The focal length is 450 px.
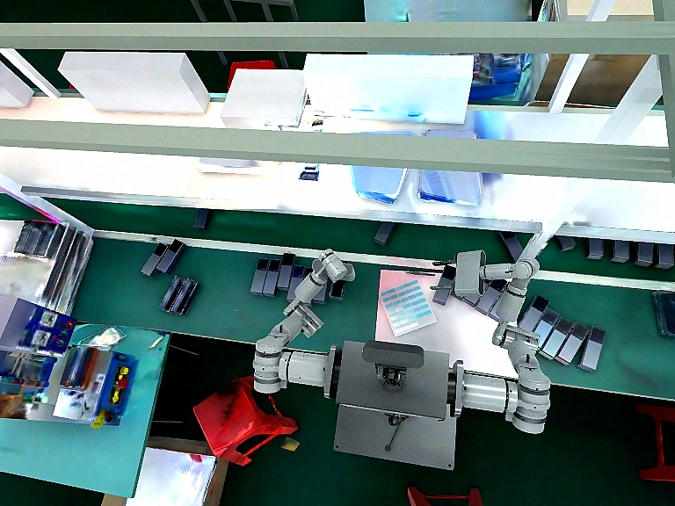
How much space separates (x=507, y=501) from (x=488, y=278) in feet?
4.609

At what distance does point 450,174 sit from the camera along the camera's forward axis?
1.560 m

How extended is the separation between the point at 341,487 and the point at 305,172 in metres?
1.704

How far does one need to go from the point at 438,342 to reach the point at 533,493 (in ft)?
3.585

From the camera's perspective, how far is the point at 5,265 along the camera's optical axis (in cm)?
204.6

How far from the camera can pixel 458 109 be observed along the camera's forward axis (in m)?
1.598

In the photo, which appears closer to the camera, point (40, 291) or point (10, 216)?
point (40, 291)

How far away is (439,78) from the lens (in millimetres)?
1472

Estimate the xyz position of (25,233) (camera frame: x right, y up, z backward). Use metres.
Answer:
(-1.400, 0.089, -2.041)

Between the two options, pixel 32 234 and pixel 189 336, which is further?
pixel 189 336

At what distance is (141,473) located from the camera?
2178 millimetres

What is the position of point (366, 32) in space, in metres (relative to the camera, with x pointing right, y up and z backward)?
(0.054, 0.405, -0.835)

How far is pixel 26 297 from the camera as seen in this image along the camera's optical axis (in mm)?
1973

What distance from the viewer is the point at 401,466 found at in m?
2.395

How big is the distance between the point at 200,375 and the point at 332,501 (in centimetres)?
103.0

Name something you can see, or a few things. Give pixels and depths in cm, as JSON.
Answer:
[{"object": "red stool", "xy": [222, 429], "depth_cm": 213.6}, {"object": "white rail", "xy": [110, 235], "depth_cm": 225.8}, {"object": "white box", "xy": [356, 96], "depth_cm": 161.1}]

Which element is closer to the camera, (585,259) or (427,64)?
(427,64)

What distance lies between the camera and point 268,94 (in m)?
1.753
